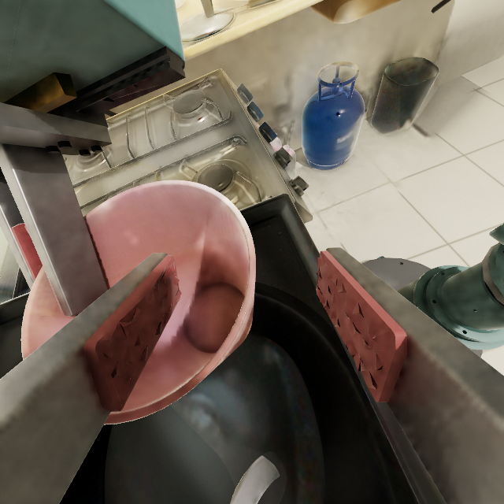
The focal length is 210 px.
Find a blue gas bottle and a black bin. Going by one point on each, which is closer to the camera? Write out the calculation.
Blue gas bottle: pixel (334, 143), depth ~ 121.6 cm
Black bin: pixel (387, 118), depth ~ 138.7 cm
Compare the depths: 121.6 < 138.7
Answer: blue gas bottle
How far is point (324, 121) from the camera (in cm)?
113.8
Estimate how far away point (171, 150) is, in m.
0.494
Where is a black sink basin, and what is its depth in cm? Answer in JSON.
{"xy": [327, 376], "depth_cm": 27.9}
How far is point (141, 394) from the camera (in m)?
0.080
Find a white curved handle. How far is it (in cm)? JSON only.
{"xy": [244, 490], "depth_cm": 30.6}
